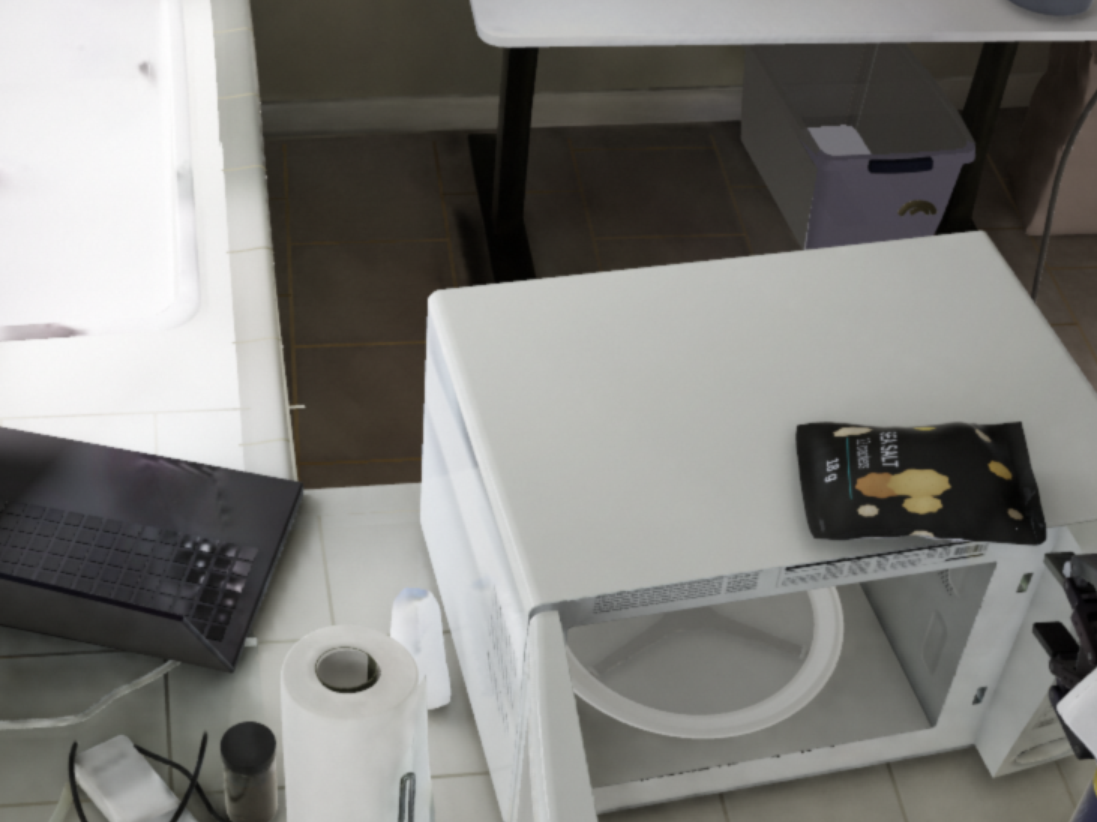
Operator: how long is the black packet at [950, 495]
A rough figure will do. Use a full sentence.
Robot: The real-world length of the black packet at [950, 495] comes to approximately 0.2 metres.
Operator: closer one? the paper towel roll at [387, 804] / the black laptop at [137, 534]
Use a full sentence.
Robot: Between the paper towel roll at [387, 804] and the black laptop at [137, 534], the one closer to the camera is the paper towel roll.
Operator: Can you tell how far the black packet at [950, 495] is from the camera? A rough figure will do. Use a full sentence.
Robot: The black packet at [950, 495] lies at roughly 1.3 metres from the camera.
